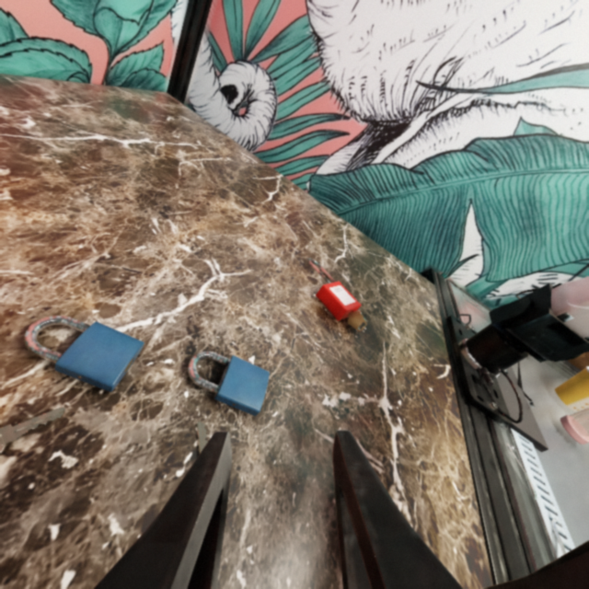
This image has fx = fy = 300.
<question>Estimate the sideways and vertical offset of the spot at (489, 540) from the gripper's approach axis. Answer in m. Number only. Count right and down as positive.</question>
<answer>0.175, 0.223</answer>
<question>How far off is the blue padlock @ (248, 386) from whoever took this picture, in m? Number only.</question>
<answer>0.224</answer>
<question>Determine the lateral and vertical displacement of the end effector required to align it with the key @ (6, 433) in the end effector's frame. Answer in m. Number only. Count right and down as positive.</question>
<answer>-0.140, 0.043</answer>
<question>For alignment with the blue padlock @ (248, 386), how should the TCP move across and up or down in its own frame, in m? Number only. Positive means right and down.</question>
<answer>-0.029, 0.077</answer>
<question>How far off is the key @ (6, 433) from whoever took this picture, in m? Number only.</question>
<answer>0.150</answer>
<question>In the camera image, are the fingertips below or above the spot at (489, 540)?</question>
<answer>above</answer>
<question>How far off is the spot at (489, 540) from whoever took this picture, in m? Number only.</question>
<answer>0.260</answer>
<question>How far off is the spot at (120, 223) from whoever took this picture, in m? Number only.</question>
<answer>0.294</answer>
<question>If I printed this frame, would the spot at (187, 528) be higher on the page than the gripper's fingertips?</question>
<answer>no</answer>
